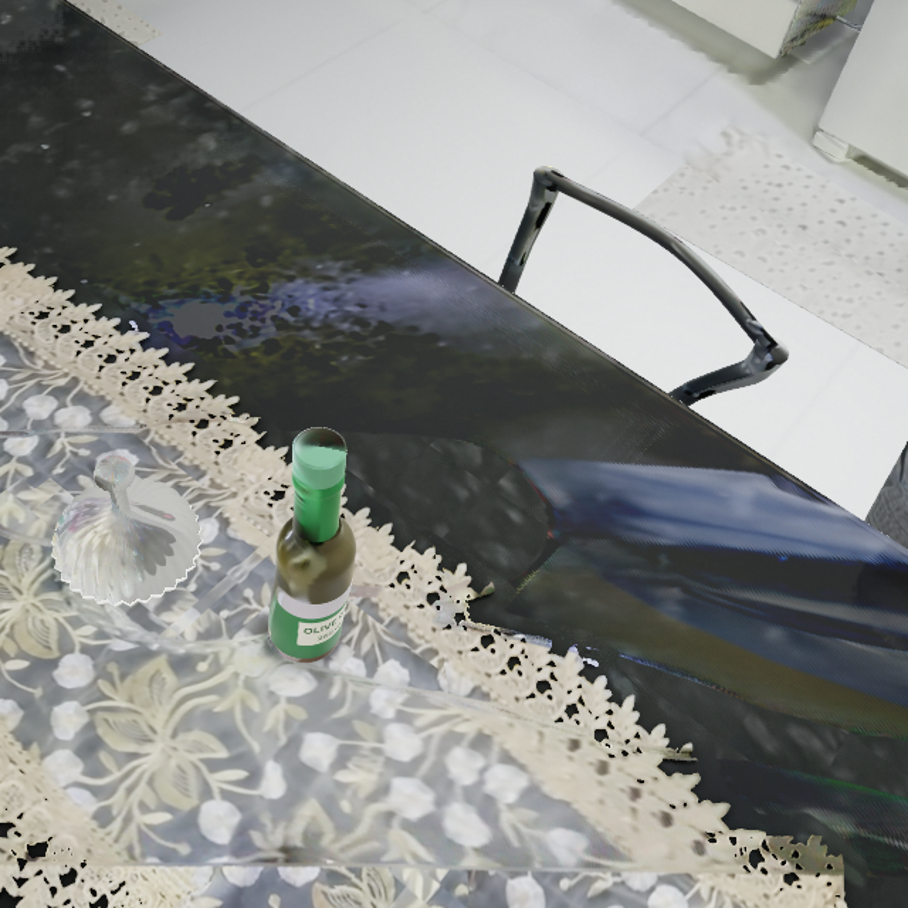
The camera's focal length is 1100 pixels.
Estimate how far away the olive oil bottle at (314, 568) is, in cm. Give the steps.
Physical span ≈ 5.1 cm
Edge pixels: (275, 564), (352, 572)
Span in pixels = sqrt((352 - 275)^2 + (572 - 564)^2) = 77 px
Depth = focal length * physical span / span in pixels = 1100 * 5.1 / 77 = 72.9 cm
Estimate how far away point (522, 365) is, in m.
1.011
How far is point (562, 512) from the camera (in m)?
0.915
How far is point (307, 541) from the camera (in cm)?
69.5
